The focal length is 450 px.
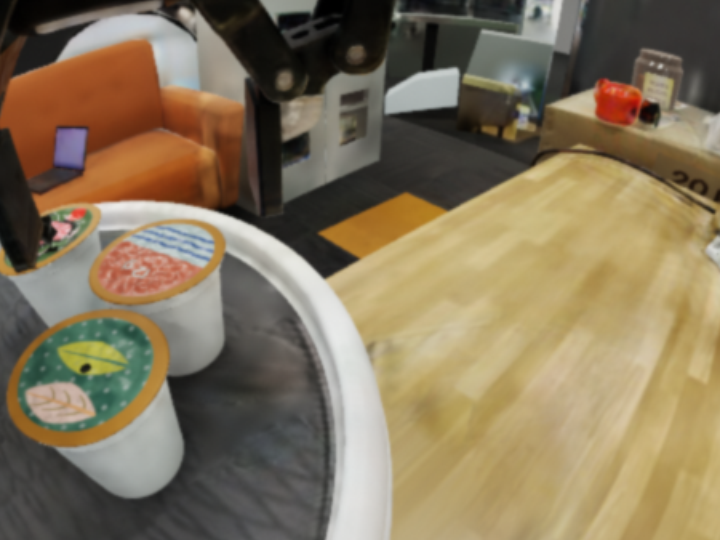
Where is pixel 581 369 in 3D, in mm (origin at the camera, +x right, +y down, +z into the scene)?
(222, 101, 402)

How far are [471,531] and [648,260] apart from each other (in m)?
0.50

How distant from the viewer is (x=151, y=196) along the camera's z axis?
60.94 inches

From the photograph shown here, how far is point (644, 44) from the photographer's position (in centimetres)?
124.7

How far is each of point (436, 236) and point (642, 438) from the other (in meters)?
0.37

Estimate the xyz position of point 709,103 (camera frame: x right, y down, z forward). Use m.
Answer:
(1.202, -0.603, 1.140)

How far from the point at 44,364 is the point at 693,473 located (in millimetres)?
455

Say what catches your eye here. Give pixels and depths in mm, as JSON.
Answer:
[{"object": "red container", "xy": [624, 101], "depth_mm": 858}, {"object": "cup", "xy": [194, 250], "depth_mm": 148}, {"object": "laptop", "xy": [76, 153], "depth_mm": 1509}]

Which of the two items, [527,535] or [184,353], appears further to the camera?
[527,535]

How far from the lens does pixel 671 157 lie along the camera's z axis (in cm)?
86.7

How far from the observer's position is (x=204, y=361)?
159 millimetres

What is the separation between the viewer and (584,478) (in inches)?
12.00

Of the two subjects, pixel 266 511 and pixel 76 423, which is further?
pixel 266 511

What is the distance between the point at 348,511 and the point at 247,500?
0.03 m

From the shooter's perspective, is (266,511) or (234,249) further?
(234,249)

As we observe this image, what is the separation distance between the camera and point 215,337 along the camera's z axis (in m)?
0.16

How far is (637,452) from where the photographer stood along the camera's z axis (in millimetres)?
317

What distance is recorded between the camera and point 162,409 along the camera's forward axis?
0.11 metres
